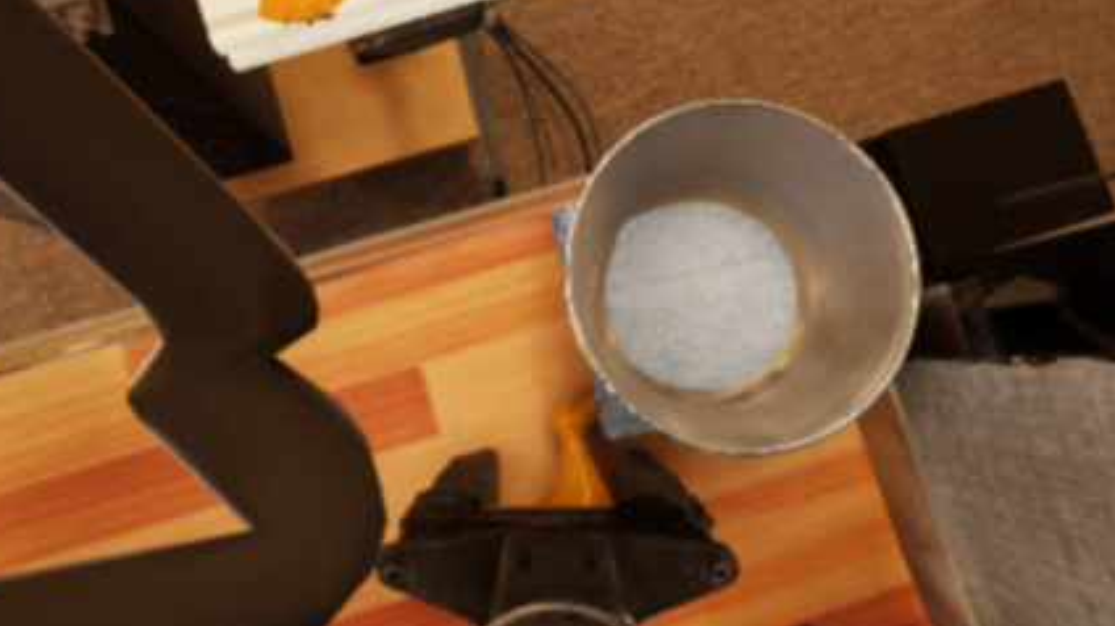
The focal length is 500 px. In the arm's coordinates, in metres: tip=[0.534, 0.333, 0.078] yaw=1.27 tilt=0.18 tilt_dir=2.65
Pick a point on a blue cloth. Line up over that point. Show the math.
Blue cloth: at (664, 293)
Going straight down, the gripper lands at: (554, 472)
Gap right in the picture ≈ 0.045 m
Gap up in the picture ≈ 0.074 m
Picture right, in the arm's axes = (cos(yaw), sin(yaw)) = (cos(1.27), sin(1.27)) = (0.296, 0.955)
Picture up, in the arm's axes = (-sin(yaw), cos(yaw)) = (-0.955, 0.296)
Move = gap right · picture right + gap up · picture up = 0.045 · (0.296, 0.955) + 0.074 · (-0.955, 0.296) = (-0.057, 0.065) m
Target = tip + move = (0.534, 0.333) + (-0.057, 0.065) = (0.477, 0.398) m
Length of the move = √((-0.057)² + 0.065²) = 0.086 m
Lined up to begin with (within 0.02 m)? 0.086 ≥ 0.02, so no
